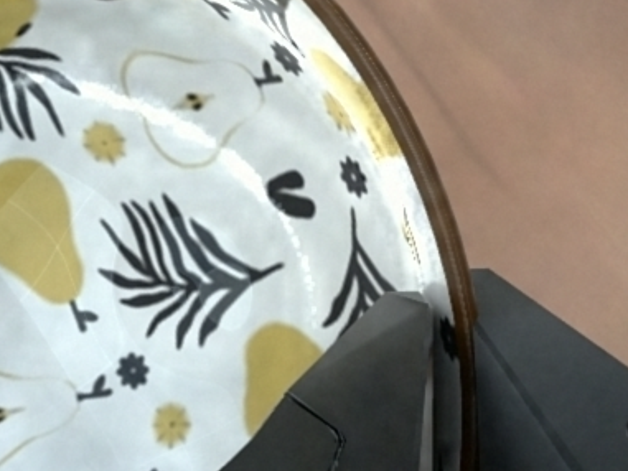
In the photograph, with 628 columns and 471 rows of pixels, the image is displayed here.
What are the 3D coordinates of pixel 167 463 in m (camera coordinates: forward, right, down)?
(0.159, -0.023, 0.036)

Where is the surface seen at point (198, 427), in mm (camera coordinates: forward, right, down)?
(159, -18, 30)

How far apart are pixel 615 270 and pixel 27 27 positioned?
0.631ft

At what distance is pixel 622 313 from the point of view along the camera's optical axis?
0.28 metres

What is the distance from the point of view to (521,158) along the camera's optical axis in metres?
0.29

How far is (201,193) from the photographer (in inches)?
6.05

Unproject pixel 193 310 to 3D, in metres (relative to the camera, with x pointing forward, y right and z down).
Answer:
(0.157, -0.019, 0.012)

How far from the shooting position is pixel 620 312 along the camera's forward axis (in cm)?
28.3

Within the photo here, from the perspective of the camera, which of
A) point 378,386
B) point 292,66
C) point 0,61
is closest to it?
point 378,386

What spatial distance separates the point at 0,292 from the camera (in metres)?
0.17

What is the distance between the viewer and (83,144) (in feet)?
0.52

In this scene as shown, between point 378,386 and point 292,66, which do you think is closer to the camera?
point 378,386

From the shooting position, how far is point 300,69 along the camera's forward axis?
0.417 ft

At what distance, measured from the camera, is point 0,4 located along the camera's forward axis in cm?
13.9

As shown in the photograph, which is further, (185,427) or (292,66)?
(185,427)

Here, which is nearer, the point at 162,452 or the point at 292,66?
the point at 292,66

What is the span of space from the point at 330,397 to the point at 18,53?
9.4 cm

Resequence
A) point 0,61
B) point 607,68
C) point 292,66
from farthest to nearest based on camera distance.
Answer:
1. point 607,68
2. point 0,61
3. point 292,66

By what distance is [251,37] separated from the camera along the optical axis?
0.13 metres

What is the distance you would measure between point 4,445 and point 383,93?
104 mm

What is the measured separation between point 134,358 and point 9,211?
0.103 ft

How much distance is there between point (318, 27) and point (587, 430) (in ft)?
0.15
